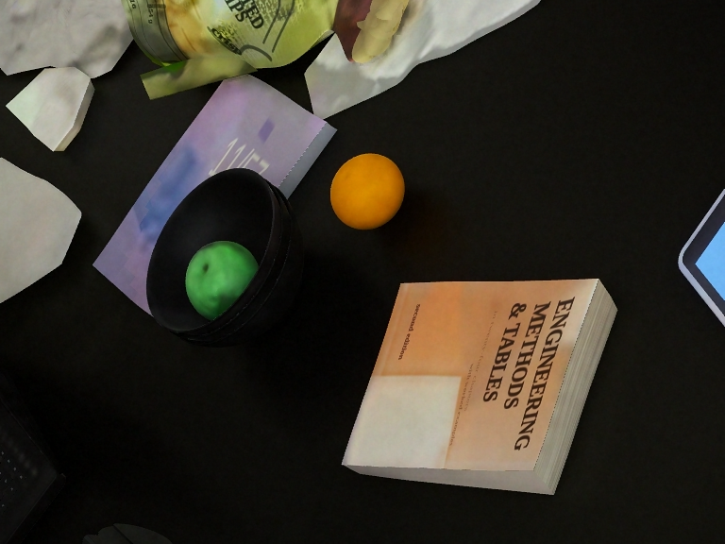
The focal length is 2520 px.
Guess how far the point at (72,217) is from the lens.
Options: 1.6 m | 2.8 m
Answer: 2.8 m
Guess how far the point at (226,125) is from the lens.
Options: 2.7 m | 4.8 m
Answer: 2.7 m
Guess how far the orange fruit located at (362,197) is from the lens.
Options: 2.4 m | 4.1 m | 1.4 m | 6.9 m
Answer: 2.4 m
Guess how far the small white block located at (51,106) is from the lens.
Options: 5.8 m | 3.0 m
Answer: 3.0 m
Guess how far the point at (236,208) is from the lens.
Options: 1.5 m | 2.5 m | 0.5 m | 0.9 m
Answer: 2.5 m
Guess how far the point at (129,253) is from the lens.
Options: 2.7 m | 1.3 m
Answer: 2.7 m
